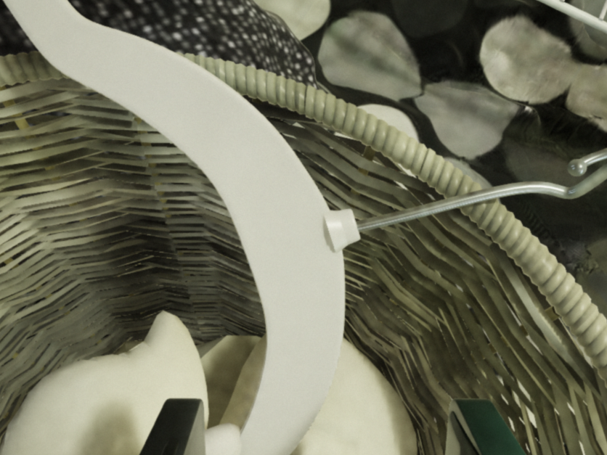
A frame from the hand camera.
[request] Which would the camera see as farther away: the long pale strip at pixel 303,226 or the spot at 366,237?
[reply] the spot at 366,237
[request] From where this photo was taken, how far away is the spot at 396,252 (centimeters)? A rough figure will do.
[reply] 18 cm
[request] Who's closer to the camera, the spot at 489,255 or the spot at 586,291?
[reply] the spot at 489,255
